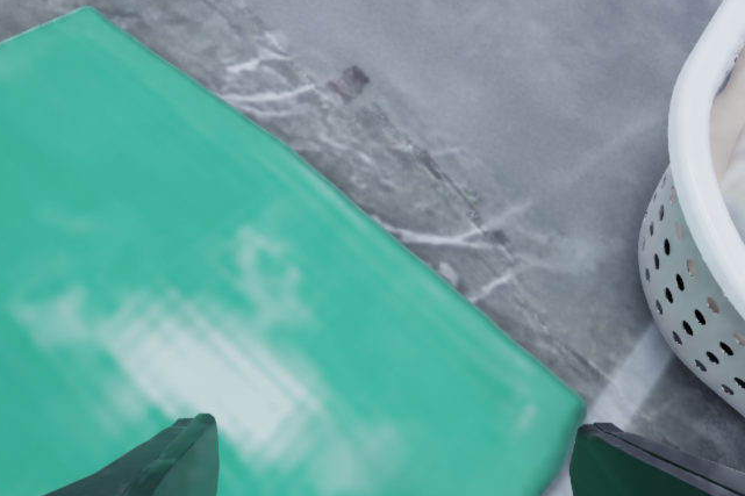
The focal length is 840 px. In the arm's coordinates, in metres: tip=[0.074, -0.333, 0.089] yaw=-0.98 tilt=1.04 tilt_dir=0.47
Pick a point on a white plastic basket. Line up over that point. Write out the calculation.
White plastic basket: at (701, 225)
Spot straight below the gripper: (263, 469)
Error right in the image ≈ 0.106 m
Error up in the image ≈ 0.059 m
Image right, in the arm's axes = (cos(yaw), sin(yaw)) = (cos(-0.98), sin(-0.98)) = (0.557, -0.830)
Image up, in the arm's axes = (-sin(yaw), cos(yaw)) = (0.830, 0.557)
Move = error right * image right + error up * image up = 0.106 * (0.557, -0.830) + 0.059 * (0.830, 0.557) = (0.108, -0.055) m
Goal = tip + move = (0.074, -0.333) + (0.108, -0.055) = (0.182, -0.388) m
Distance to move = sqrt(0.108^2 + (-0.055)^2) = 0.121 m
Lined up to begin with (within 0.02 m)? 0.121 >= 0.02, so no
